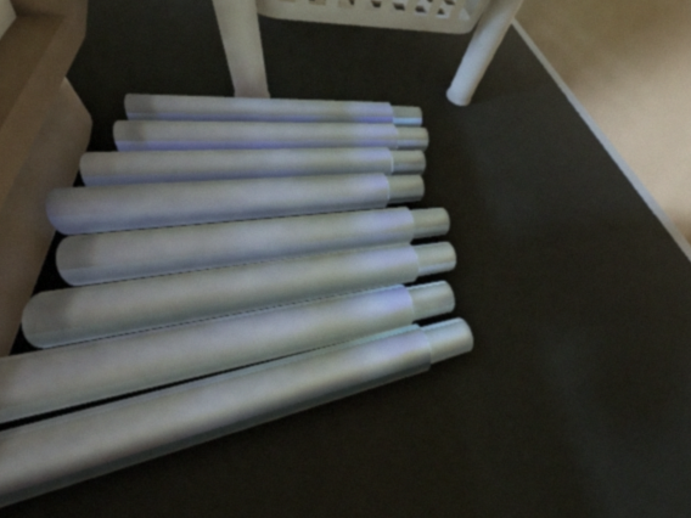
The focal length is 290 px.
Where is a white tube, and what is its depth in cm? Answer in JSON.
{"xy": [39, 463], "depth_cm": 7.1}
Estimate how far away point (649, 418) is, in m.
0.131
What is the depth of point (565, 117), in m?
0.241
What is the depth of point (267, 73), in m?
0.183
